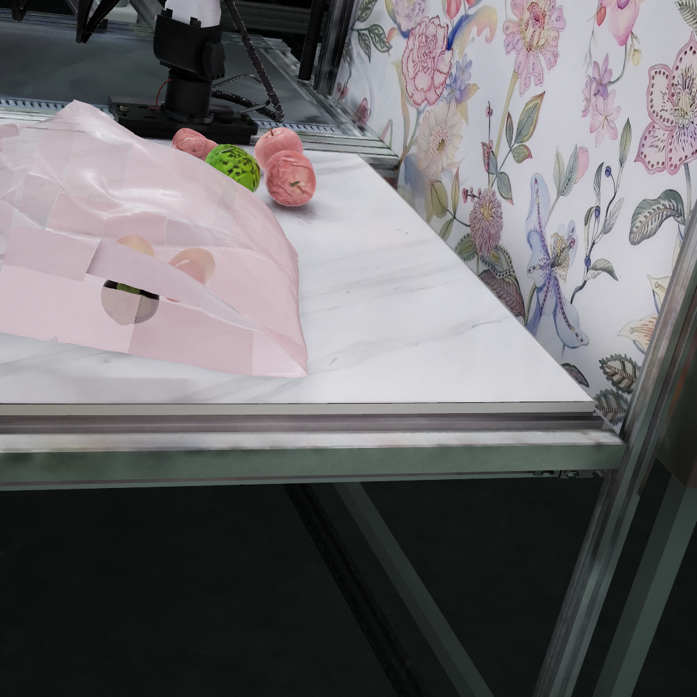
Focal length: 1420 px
Pixel column 327, row 136 vs the red fruit at pixel column 291, row 186: how much deeper into the scene is the first?
[A] 1 ft
[B] 2 ft
[A]
Distance from camera to the pink plastic bag at pixel column 219, row 259: does it exceed 9 ft?
[A] No
[B] Yes
[A]
How far back from pixel column 365, row 239 is pixel column 156, row 7 along the optical axis?
[A] 9 ft
[B] 4 ft
[C] 1 ft
[D] 2 ft
[D]
Pixel column 429, row 408 — depth?
[A] 3 ft
[B] 2 ft
[C] 8 ft
[D] 5 ft
[D]
Compute the depth of pixel column 301, row 472 in camera coordinates.
[A] 4 ft
[B] 1 ft
[C] 2 ft
[A]
Which is the more distant of pixel column 557, row 94 and pixel column 357, row 480?
[A] pixel column 557, row 94
[B] pixel column 357, row 480
[A]
